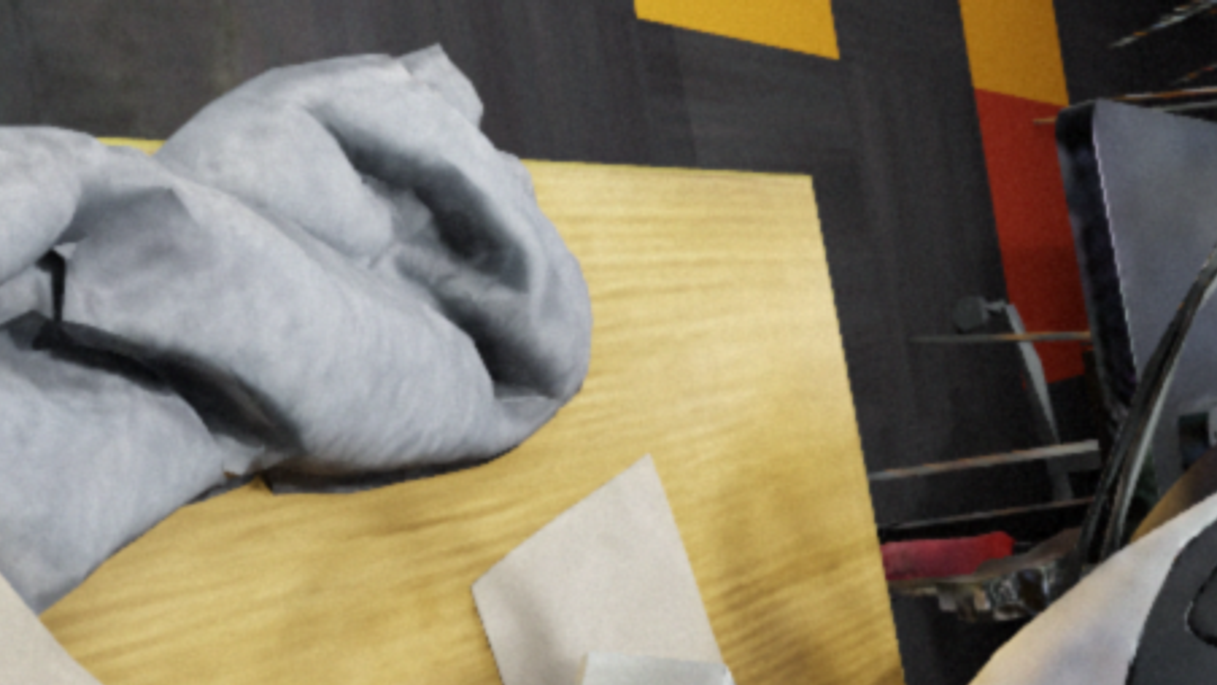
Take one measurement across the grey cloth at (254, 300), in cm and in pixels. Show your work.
True size ≈ 9.3 cm
Edges: (216, 97), (291, 493)
Apparent size = √((291 − 216)² + (493 − 97)²) = 403 px
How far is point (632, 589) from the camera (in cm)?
46.9
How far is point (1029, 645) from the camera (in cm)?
19.7
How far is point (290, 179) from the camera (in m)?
0.344
